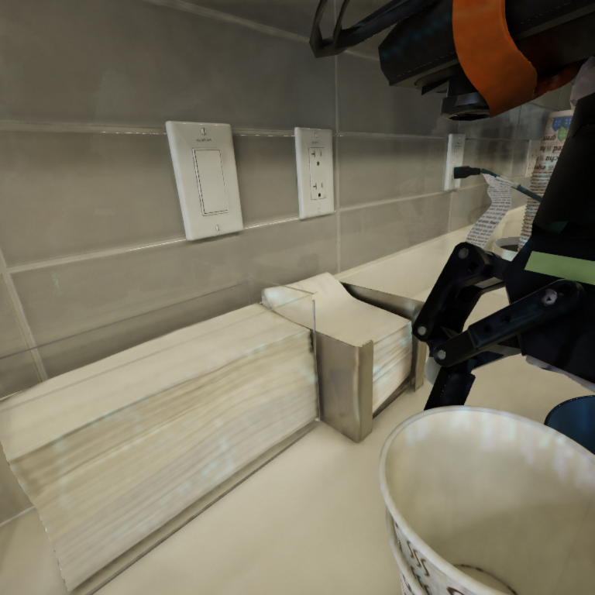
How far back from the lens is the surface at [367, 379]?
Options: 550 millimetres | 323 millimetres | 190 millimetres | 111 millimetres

323 millimetres

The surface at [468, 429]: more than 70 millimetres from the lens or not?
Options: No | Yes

Yes

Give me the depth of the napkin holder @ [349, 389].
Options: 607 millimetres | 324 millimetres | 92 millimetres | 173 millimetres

324 millimetres

